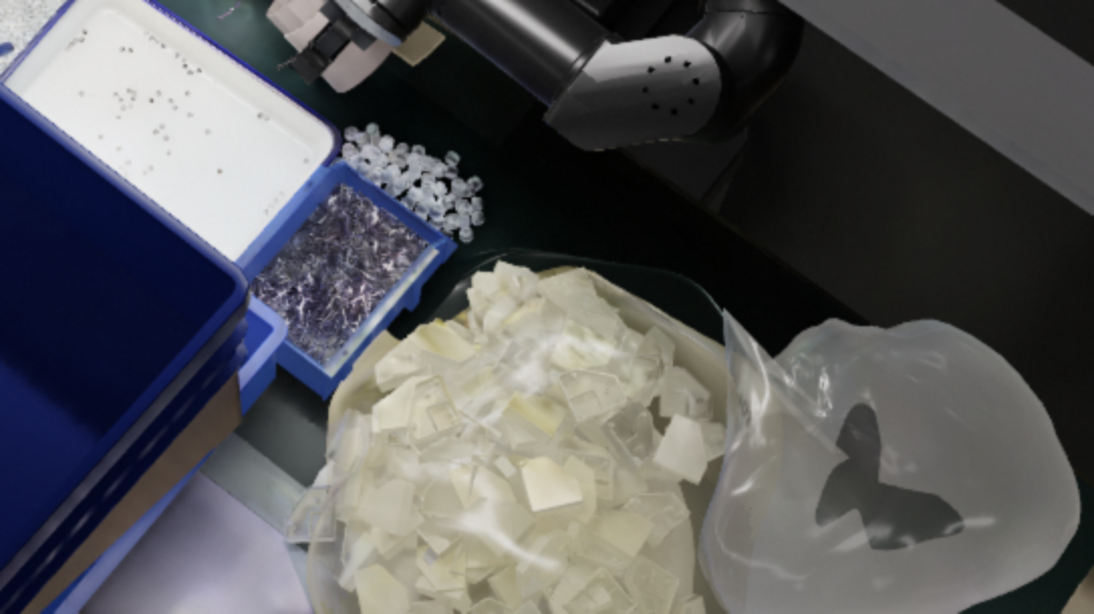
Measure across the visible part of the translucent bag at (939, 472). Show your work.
Physical span ≈ 32.1 cm
Edge pixels: (725, 460), (1075, 480)
Span in pixels = √((1075 - 725)² + (480 - 460)²) = 351 px
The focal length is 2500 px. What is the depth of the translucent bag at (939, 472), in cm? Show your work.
Distance = focal length × physical span / span in pixels = 2500 × 32.1 / 351 = 228.6 cm
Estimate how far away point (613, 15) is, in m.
2.820
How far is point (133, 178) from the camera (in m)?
2.306
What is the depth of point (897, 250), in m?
3.141
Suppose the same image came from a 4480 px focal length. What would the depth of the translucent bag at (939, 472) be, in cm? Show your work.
Distance = focal length × physical span / span in pixels = 4480 × 32.1 / 351 = 409.7 cm
